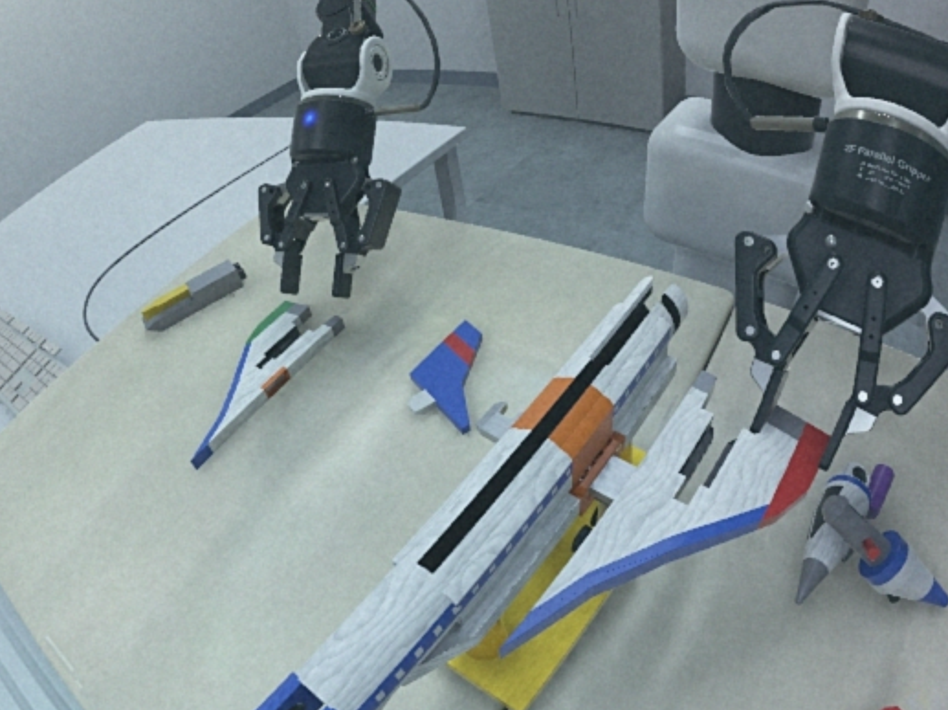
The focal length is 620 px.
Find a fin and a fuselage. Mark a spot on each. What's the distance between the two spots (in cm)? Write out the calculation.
Fin: at (433, 382), depth: about 50.8 cm
Fuselage: at (411, 617), depth: about 23.9 cm
Gap in the image plane: about 11.5 cm
Depth gap = 50.8 - 23.9 = 26.9 cm
Distance = sqrt(gap in the image plane^2 + depth gap^2) = sqrt(11.5^2 + 26.9^2) = 29.3 cm
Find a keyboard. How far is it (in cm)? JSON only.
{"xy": [2, 360], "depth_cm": 93.0}
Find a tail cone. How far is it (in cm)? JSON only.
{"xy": [899, 567], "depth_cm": 28.5}
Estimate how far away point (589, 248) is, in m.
2.107
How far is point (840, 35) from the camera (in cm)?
21.3
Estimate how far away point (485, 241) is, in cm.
64.7
